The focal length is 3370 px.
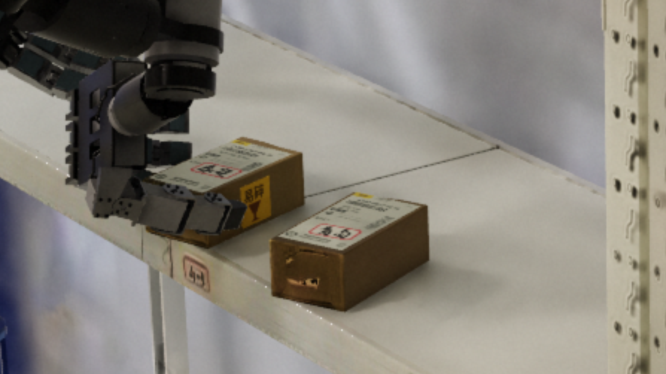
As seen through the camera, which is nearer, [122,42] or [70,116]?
[122,42]

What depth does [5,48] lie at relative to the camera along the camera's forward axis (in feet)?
11.469

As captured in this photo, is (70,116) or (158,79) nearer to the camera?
(158,79)

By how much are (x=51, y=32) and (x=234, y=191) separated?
1.589 ft

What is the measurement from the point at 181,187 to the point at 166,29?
0.925ft

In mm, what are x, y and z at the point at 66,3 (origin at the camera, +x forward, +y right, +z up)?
(2764, -218, 150)

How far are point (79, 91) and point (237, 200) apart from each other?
7.21 inches

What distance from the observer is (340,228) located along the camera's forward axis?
3.092m

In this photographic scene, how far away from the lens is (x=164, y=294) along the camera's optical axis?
4143 millimetres

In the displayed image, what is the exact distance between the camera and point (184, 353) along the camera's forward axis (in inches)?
164.86

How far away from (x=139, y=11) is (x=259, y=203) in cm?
45.8

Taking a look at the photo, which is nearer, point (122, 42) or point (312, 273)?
point (122, 42)

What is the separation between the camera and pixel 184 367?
13.756 feet

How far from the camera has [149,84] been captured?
292.7 centimetres

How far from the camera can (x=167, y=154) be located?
3.316 metres

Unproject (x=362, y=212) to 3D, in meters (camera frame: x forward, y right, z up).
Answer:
(3.130, 0.028, -0.024)

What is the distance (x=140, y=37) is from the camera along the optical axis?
112.58 inches

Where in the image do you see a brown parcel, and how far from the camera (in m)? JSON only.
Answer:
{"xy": [352, 261], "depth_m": 3.046}
